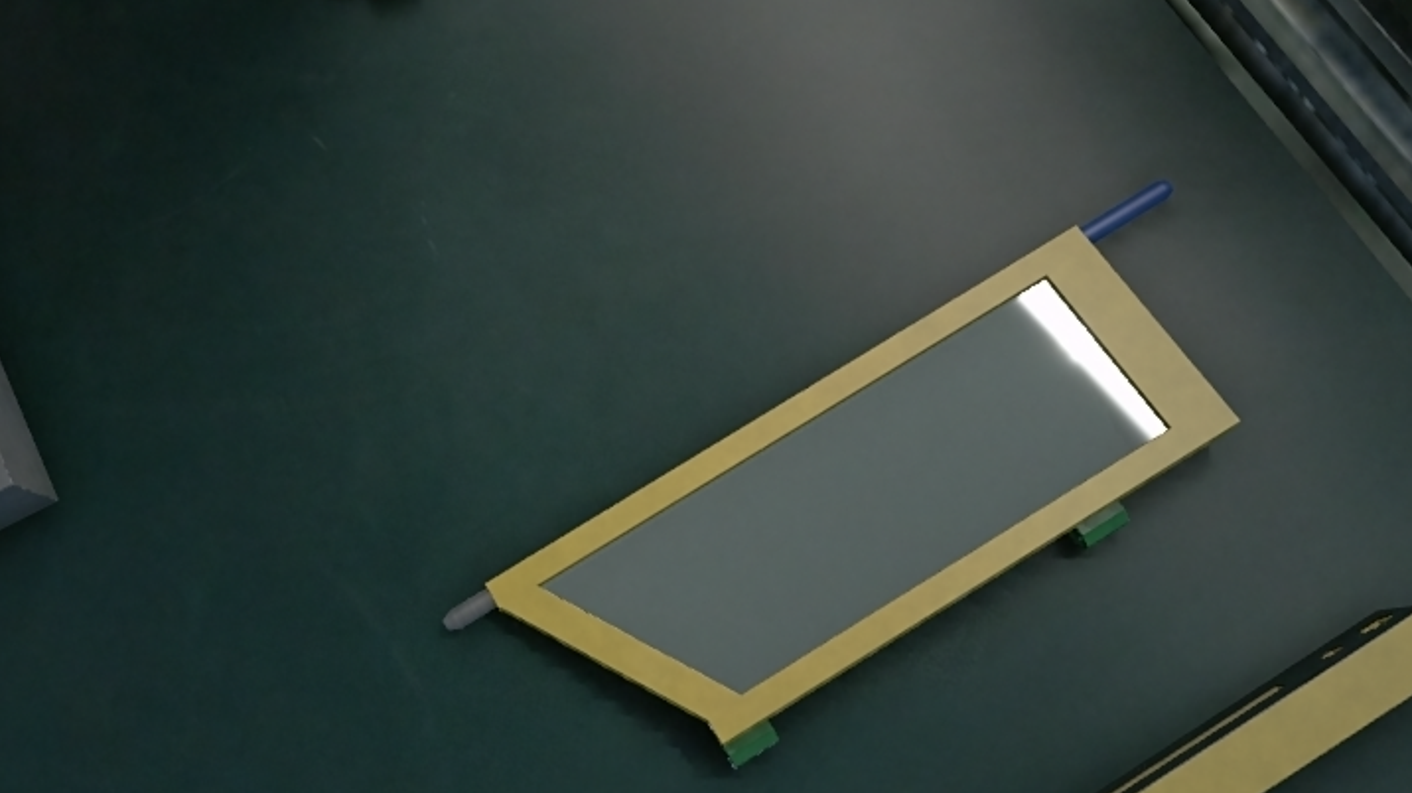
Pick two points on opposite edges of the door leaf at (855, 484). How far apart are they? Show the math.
Actual span ≈ 6.0 cm
Opposite edges: (800, 392), (935, 615)
Apparent span = sqrt((935 - 800)^2 + (615 - 392)^2) = 261 px
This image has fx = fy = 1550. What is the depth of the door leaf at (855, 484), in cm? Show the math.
Distance = focal length * actual span / apparent span = 1550 * 6.0 / 261 = 35.6 cm
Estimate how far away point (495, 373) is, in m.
0.384
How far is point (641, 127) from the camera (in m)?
0.397
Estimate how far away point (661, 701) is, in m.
0.363
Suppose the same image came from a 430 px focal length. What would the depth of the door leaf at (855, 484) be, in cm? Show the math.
Distance = focal length * actual span / apparent span = 430 * 6.0 / 261 = 9.9 cm
